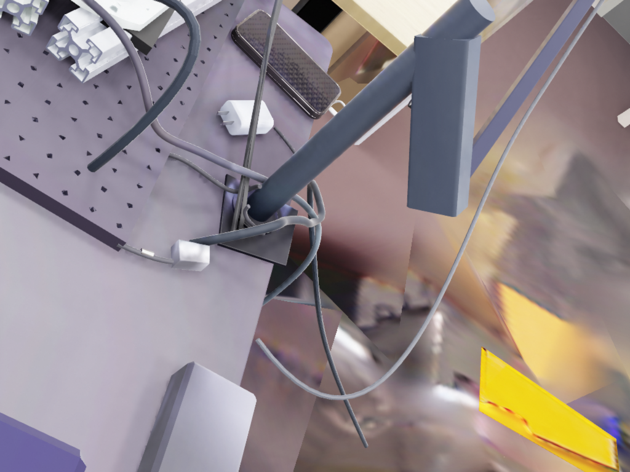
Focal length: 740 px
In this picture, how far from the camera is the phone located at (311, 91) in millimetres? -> Around 896 millimetres
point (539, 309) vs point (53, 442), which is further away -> Point (539, 309)
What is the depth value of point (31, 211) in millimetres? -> Around 590 millimetres
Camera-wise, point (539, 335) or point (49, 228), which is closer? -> Point (49, 228)
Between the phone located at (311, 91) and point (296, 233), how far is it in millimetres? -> Around 973 millimetres
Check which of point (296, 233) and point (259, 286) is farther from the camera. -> Point (296, 233)
